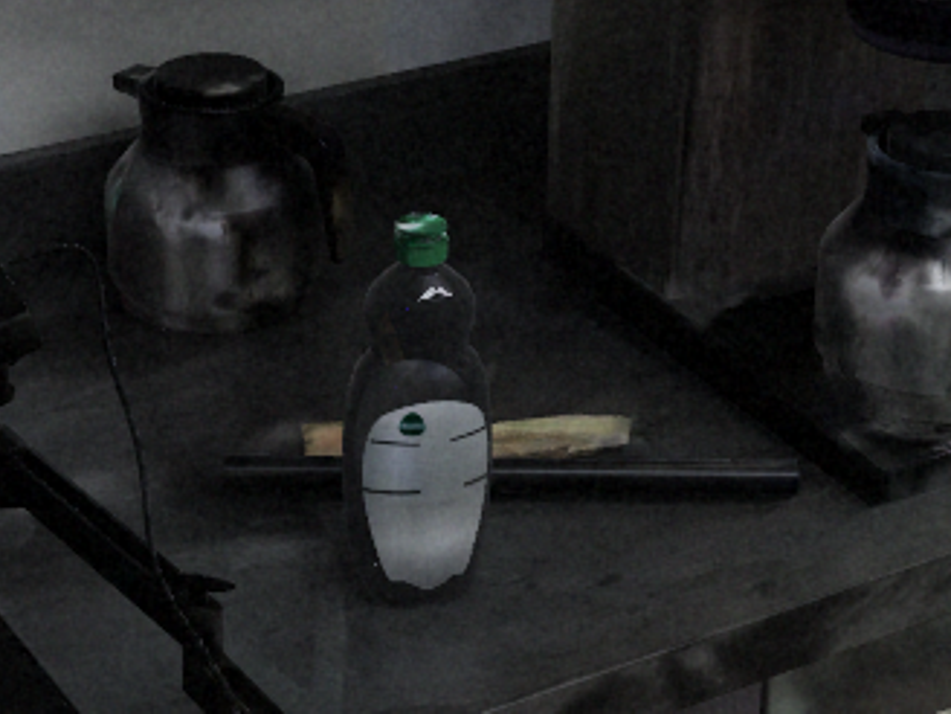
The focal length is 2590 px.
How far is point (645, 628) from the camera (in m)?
1.51
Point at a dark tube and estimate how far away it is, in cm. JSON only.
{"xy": [627, 483], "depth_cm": 163.7}
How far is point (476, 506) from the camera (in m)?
1.51
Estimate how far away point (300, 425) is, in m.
1.73
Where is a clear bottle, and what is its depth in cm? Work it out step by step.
Location: (430, 445)
Edges: (342, 433), (492, 433)
Apparent size = 492 - 342 = 150 px
Physical size ≈ 8.7 cm
Distance = focal length * physical size / apparent size = 2590 * 8.7 / 150 = 150.2 cm
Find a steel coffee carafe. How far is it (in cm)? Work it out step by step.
Location: (216, 198)
Edges: (222, 52), (237, 333)
Apparent size = sqrt((237 - 222)^2 + (333 - 52)^2) = 281 px
Physical size ≈ 20.3 cm
Distance = focal length * physical size / apparent size = 2590 * 20.3 / 281 = 187.1 cm
